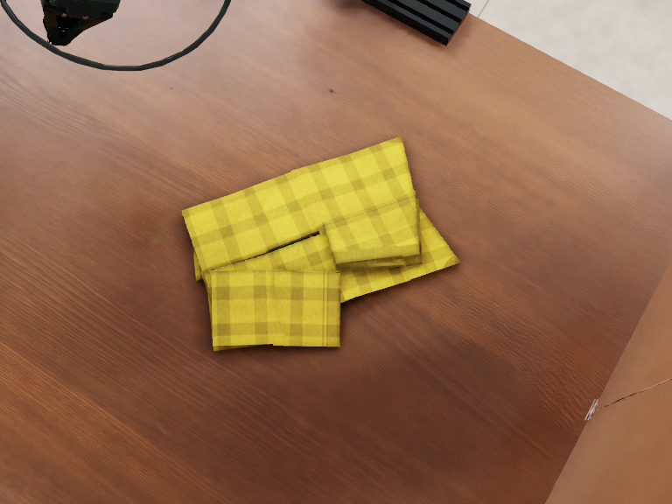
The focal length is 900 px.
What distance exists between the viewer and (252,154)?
3.481 ft

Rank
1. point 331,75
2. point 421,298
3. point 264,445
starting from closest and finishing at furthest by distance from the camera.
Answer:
point 264,445, point 421,298, point 331,75

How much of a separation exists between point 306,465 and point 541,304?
0.32 m

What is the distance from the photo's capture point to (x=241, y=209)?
3.332ft

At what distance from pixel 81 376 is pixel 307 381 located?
9.47 inches

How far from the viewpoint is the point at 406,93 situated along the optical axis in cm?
110.0

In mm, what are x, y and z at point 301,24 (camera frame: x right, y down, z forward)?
(-43, -285, 1128)

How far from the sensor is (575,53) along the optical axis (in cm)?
202.0

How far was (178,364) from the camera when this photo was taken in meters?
0.97

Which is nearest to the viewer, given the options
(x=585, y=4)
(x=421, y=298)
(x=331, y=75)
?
(x=421, y=298)

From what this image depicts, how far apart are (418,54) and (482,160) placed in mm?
162

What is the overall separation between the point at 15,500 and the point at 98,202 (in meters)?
0.34

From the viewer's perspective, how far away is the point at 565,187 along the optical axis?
3.491 ft

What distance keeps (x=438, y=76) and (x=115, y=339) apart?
1.635 ft

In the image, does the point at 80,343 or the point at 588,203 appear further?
the point at 588,203

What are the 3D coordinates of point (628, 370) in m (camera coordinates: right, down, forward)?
(0.301, 0.122, 0.927)

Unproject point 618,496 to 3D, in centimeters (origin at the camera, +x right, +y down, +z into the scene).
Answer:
(22.8, 19.7, 72.6)

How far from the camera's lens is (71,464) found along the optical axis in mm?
927

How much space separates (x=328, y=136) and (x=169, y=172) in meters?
0.19

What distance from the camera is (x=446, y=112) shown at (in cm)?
109.3

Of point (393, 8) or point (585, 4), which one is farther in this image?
point (585, 4)

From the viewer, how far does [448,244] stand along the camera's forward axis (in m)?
1.03

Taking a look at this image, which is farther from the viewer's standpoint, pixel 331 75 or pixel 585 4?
pixel 585 4
